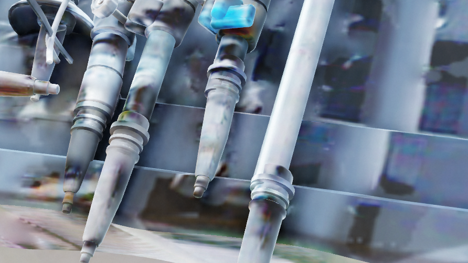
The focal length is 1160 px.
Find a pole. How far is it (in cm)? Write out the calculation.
Pixel: (101, 87)
Endpoints: (73, 111), (111, 119)
Span in the image = √((111 - 73)² + (119 - 111)²) = 39 px
Real span ≈ 1.8 cm
Distance from the camera = focal length × real span / span in the image = 1160 × 1.8 / 39 = 53.5 cm
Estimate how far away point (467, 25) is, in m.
0.582
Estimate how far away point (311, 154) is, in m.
0.537
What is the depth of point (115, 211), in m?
0.513
